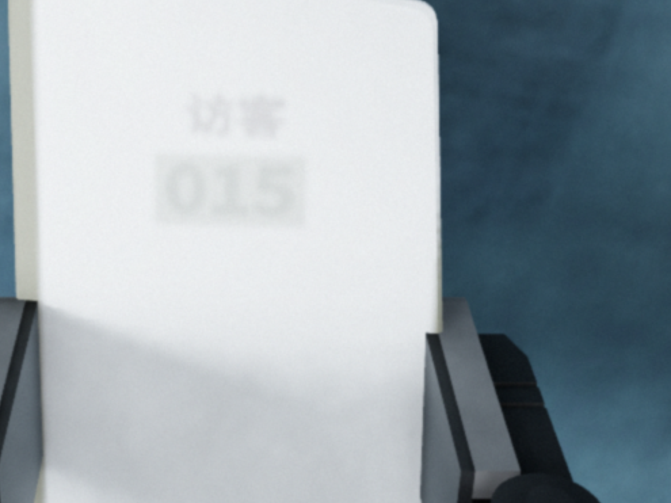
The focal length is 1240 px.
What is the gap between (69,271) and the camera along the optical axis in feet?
0.535

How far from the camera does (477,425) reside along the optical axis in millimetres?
148

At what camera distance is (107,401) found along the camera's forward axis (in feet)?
0.552

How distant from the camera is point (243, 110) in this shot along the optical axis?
0.155m

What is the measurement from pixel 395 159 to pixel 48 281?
0.049 meters

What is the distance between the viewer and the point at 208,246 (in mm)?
161

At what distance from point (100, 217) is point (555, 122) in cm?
8.9

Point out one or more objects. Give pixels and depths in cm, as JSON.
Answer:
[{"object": "white rectangular block", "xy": [307, 174], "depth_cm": 15.8}]

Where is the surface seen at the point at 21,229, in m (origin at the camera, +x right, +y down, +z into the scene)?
(-0.041, -0.003, 0.162)

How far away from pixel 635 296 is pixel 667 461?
0.043 metres

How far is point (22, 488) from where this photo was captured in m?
0.154

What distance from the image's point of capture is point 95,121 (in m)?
0.156

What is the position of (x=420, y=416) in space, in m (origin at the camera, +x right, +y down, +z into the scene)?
(0.011, 0.021, 0.166)

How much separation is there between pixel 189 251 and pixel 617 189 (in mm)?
94

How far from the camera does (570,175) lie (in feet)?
0.727
